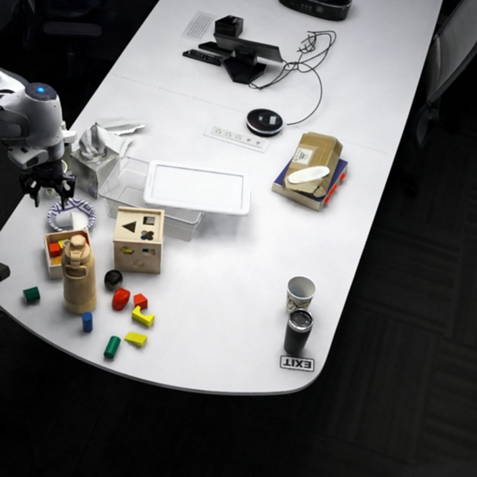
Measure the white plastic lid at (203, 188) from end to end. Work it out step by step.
True span ≈ 34.0 cm
Edge pixels: (143, 181), (250, 195)
Span in pixels = √((250 − 143)² + (195 − 181)²) = 108 px
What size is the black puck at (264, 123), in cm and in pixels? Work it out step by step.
True span ≈ 13.6 cm
Edge pixels: (246, 123), (283, 123)
Span in pixels = 283 − 246 = 37 px
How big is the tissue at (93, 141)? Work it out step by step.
True span ≈ 11.0 cm
Edge pixels: (83, 156), (103, 127)
Span in pixels = √((103 − 83)² + (156 − 127)²) = 35 px
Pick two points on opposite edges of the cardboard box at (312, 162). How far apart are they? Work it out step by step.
True span ≈ 15.0 cm
Edge pixels: (293, 156), (334, 171)
Span in pixels = √((334 − 293)² + (171 − 156)²) = 44 px
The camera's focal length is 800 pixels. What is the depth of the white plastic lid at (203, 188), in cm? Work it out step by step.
Distance = focal length × true span / span in pixels = 800 × 34.0 / 108 = 251.9 cm
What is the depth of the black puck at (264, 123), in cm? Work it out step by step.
Distance = focal length × true span / span in pixels = 800 × 13.6 / 37 = 294.1 cm
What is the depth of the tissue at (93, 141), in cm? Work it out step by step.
Distance = focal length × true span / span in pixels = 800 × 11.0 / 35 = 251.4 cm
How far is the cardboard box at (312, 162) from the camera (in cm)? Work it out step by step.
Distance = focal length × true span / span in pixels = 800 × 15.0 / 44 = 272.7 cm
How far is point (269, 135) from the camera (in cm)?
293.2
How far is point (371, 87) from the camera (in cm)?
323.4
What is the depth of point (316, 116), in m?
3.06
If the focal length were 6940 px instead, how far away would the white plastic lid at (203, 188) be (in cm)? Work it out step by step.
Distance = focal length × true span / span in pixels = 6940 × 34.0 / 108 = 2184.8 cm
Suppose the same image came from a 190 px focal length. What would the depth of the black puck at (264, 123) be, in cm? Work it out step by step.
Distance = focal length × true span / span in pixels = 190 × 13.6 / 37 = 69.8 cm
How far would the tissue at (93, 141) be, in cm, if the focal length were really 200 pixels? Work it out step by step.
Distance = focal length × true span / span in pixels = 200 × 11.0 / 35 = 62.9 cm
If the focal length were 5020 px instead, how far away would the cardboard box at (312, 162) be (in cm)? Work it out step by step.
Distance = focal length × true span / span in pixels = 5020 × 15.0 / 44 = 1711.4 cm
